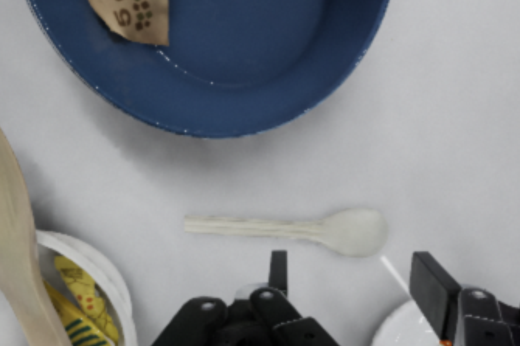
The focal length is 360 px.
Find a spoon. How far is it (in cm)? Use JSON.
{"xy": [339, 236], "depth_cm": 26.5}
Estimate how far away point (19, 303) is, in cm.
21.2
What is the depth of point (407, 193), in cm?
26.6
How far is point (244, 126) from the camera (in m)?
0.19
